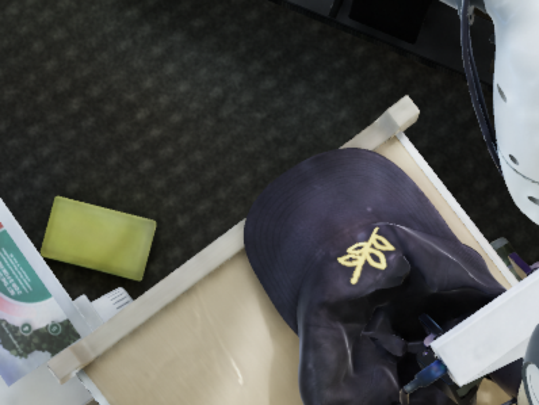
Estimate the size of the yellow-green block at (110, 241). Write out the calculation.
Physical span ≈ 11.4 cm
Edges: (47, 225), (148, 251)
Span in the image = √((148 − 47)² + (251 − 225)²) = 104 px
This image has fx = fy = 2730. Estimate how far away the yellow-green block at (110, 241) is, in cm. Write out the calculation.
Distance = focal length × physical span ÷ span in the image = 2730 × 11.4 ÷ 104 = 299.2 cm
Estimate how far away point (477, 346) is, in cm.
213.0
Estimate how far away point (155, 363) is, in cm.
231.3
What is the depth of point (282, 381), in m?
2.325
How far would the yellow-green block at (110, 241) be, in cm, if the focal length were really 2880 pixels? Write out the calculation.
Distance = focal length × physical span ÷ span in the image = 2880 × 11.4 ÷ 104 = 315.7 cm
